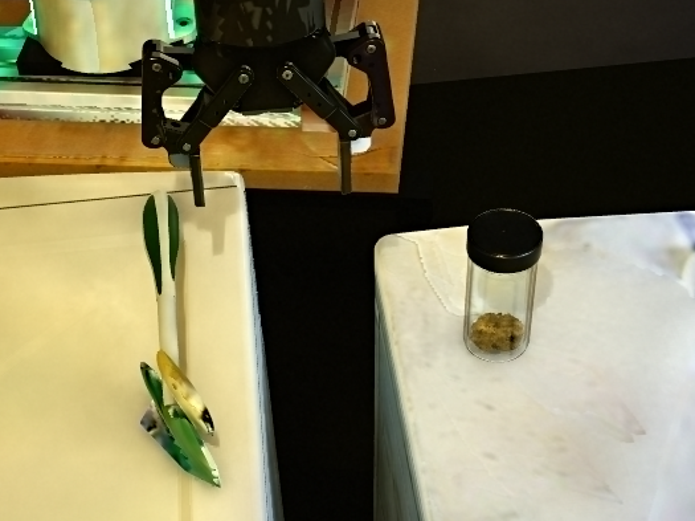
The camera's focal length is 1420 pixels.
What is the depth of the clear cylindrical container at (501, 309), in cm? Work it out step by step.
Real size ≈ 4.6 cm
Edges: (464, 306), (531, 313)
Size in pixels = √((531 - 464)² + (313 - 306)²) = 67 px
Distance from the camera = focal length · real size / size in pixels = 1420 · 4.6 / 67 = 97.5 cm
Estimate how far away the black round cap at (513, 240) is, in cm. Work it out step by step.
Real size ≈ 4.9 cm
Edges: (467, 240), (542, 240)
Size in pixels = 542 - 467 = 75 px
Distance from the camera = focal length · real size / size in pixels = 1420 · 4.9 / 75 = 92.8 cm
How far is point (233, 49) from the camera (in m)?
0.820
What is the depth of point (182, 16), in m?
1.515
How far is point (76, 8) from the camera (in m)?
1.431
